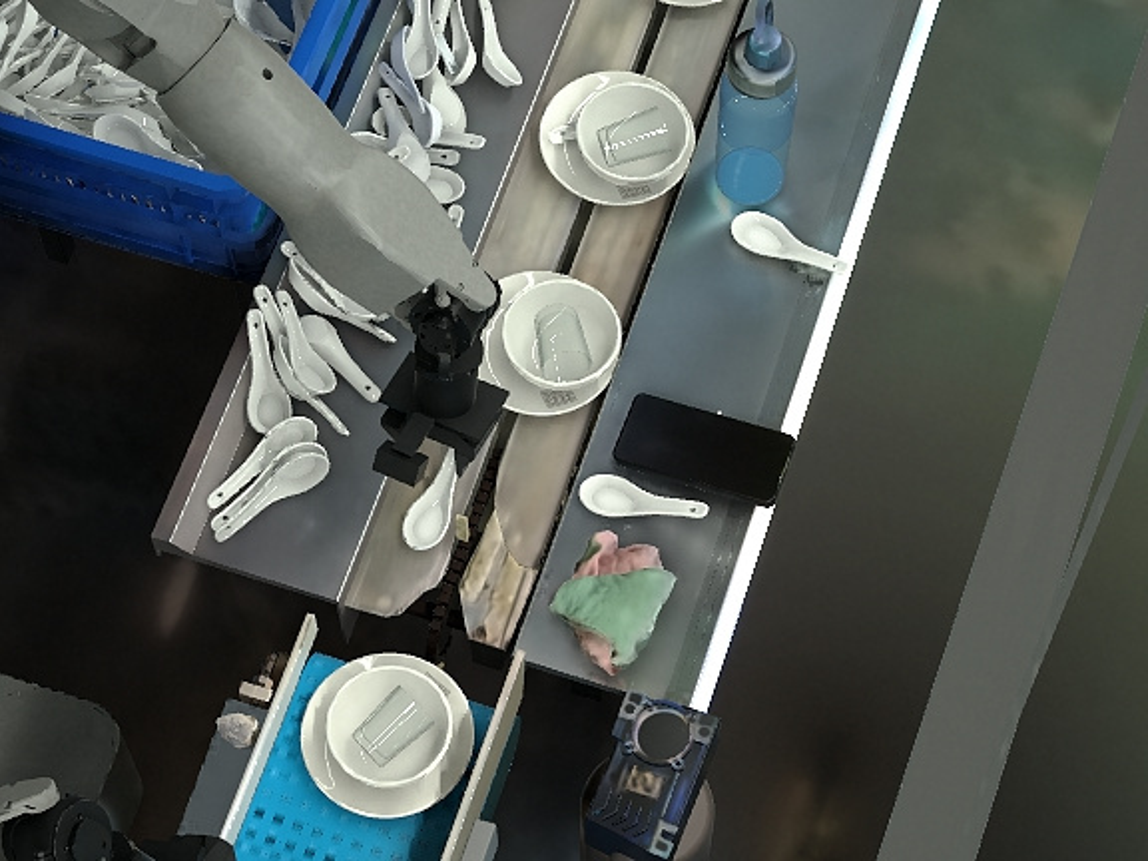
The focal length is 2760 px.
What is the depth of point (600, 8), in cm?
289.4
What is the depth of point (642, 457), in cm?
262.1
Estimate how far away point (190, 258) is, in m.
2.834
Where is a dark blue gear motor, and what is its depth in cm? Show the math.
Pixel: (650, 754)
Edges: (590, 773), (707, 782)
Size in pixels = √((707 − 590)² + (782 − 773)²) = 117 px
True size ≈ 10.8 cm
Distance = focal length × true size ÷ size in pixels = 2760 × 10.8 ÷ 117 = 254.8 cm
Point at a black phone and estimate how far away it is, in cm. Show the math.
Pixel: (708, 455)
Edges: (622, 426), (786, 473)
Size in pixels = √((786 − 622)² + (473 − 426)²) = 171 px
True size ≈ 16.4 cm
Distance = focal length × true size ÷ size in pixels = 2760 × 16.4 ÷ 171 = 264.7 cm
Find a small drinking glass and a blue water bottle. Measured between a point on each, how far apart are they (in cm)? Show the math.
Small drinking glass: at (401, 710), depth ≈ 246.0 cm
Blue water bottle: at (762, 150), depth ≈ 265.2 cm
Difference in the image plane ≈ 62.5 cm
Depth difference = 265.2 − 246.0 = 19.2 cm
Distance = √(difference in the image plane² + depth difference²) = √(62.5² + 19.2²) = 65.4 cm
